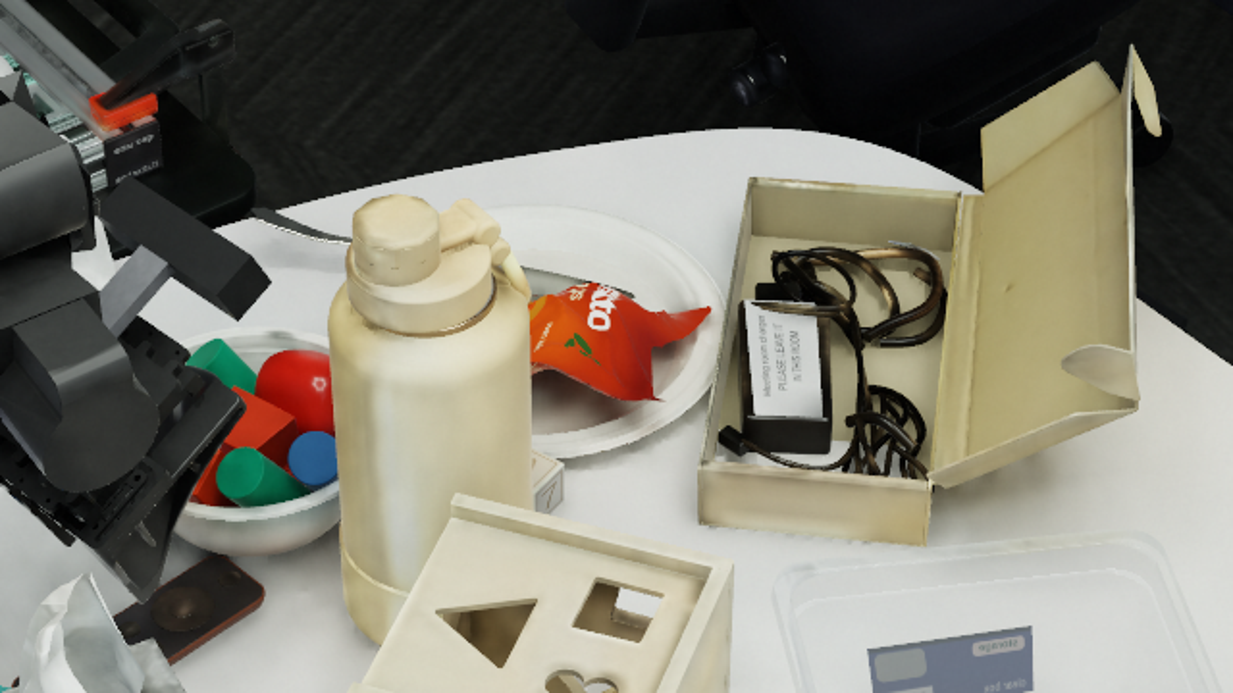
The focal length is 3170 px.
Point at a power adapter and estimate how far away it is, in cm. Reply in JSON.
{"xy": [773, 341], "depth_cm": 177.0}
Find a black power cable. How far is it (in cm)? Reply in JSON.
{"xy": [833, 256], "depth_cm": 185.6}
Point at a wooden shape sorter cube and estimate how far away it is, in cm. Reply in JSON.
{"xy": [686, 665], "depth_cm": 142.8}
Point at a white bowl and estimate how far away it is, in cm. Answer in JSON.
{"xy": [236, 539], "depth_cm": 164.9}
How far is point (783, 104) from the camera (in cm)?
330.7
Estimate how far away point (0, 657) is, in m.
1.62
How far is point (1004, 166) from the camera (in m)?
1.84
